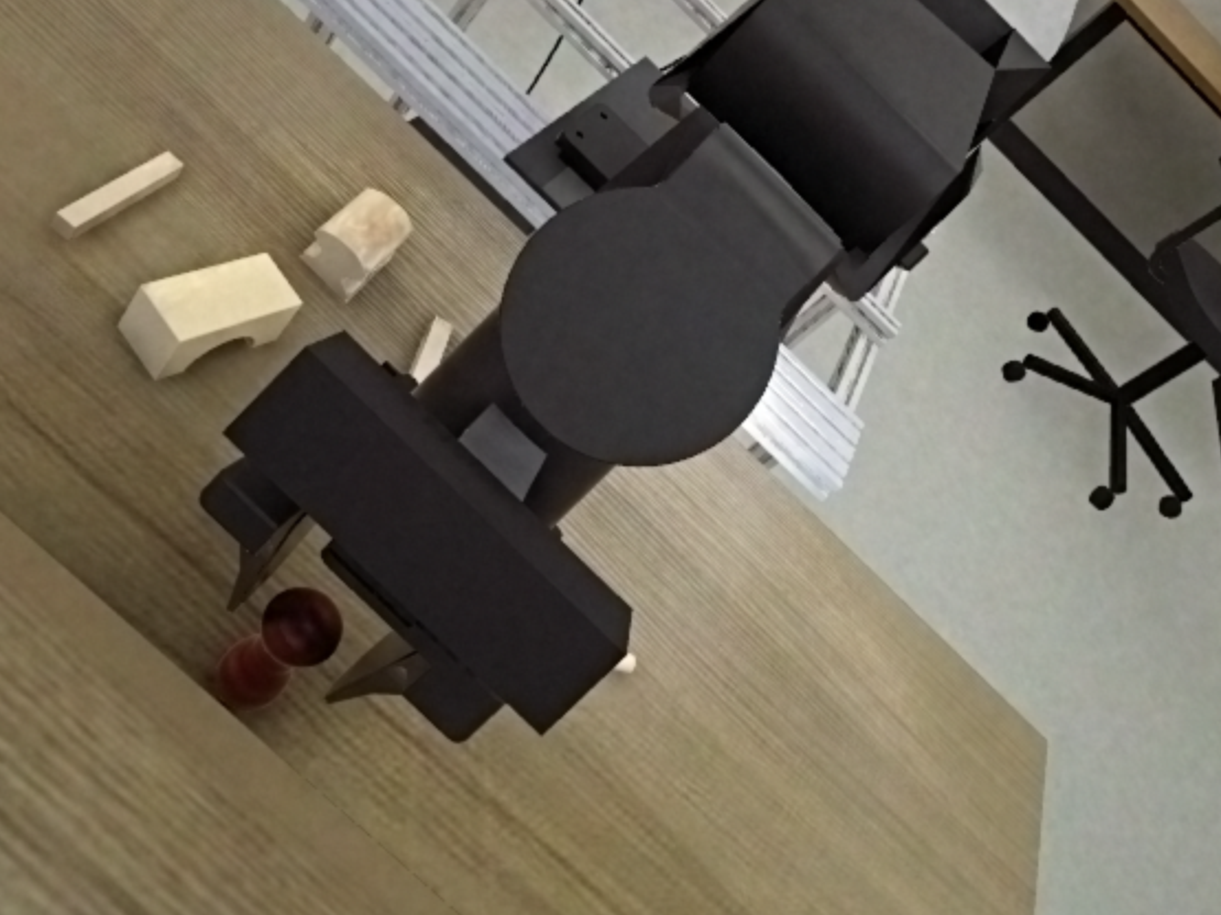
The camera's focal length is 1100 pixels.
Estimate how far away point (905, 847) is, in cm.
55.5
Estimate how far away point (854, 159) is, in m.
0.281
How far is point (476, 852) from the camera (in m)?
0.413
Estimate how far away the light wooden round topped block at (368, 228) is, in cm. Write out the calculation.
Physical span ≈ 5.3 cm
Opposite edges: (321, 277), (395, 202)
Span in pixels = √((395 − 321)² + (277 − 202)²) = 105 px
Distance = focal length × physical span / span in pixels = 1100 × 5.3 / 105 = 55.5 cm
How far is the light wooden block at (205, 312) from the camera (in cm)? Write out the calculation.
Physical span ≈ 6.7 cm
Opposite edges: (128, 339), (289, 284)
Span in pixels = √((289 − 128)² + (339 − 284)²) = 170 px
Distance = focal length × physical span / span in pixels = 1100 × 6.7 / 170 = 43.4 cm
